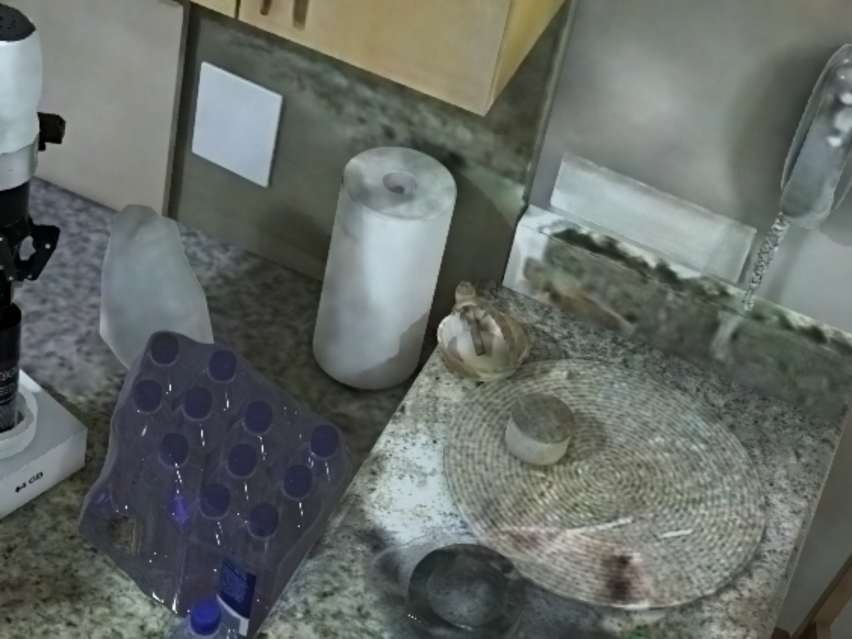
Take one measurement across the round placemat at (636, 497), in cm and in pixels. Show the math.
Physical span ≈ 37.2 cm
Opposite edges: (466, 396), (747, 563)
Span in the image = √((747 − 466)² + (563 − 396)²) = 327 px
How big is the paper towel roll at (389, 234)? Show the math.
Physical span ≈ 31.0 cm
Opposite edges: (359, 387), (407, 148)
Span in the image = √((407 − 359)² + (387 − 148)²) = 244 px
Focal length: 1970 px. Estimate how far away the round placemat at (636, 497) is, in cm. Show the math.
Depth = focal length × physical span ÷ span in the image = 1970 × 37.2 ÷ 327 = 224.1 cm
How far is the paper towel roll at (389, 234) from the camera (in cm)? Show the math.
Depth = focal length × physical span ÷ span in the image = 1970 × 31.0 ÷ 244 = 250.3 cm
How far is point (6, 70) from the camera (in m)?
1.830
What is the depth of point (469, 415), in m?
2.272
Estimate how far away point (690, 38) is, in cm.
221.6
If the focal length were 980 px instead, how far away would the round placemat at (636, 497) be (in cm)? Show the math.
Depth = focal length × physical span ÷ span in the image = 980 × 37.2 ÷ 327 = 111.5 cm
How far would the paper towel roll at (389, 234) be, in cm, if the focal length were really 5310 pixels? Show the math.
Depth = focal length × physical span ÷ span in the image = 5310 × 31.0 ÷ 244 = 674.6 cm
